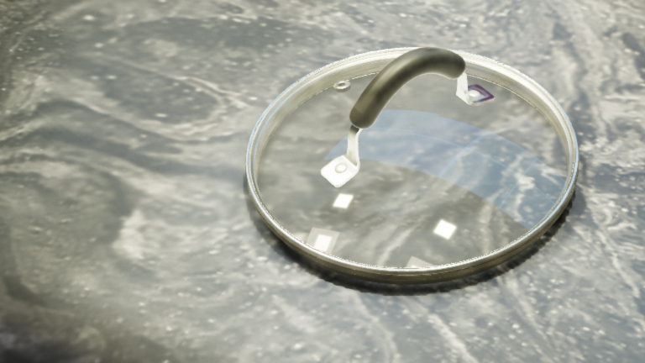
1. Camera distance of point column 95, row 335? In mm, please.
759
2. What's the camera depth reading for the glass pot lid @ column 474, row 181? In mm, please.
782
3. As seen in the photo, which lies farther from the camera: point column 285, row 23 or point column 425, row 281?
point column 285, row 23
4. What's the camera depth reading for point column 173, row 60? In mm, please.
905
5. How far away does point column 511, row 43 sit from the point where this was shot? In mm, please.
895
